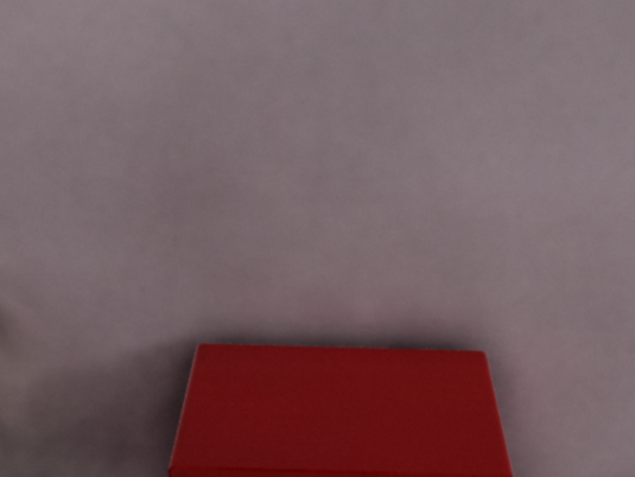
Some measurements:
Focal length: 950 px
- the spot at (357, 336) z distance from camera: 4.0 inches.
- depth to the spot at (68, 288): 4.0 inches.
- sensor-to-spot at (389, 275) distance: 3.9 inches.
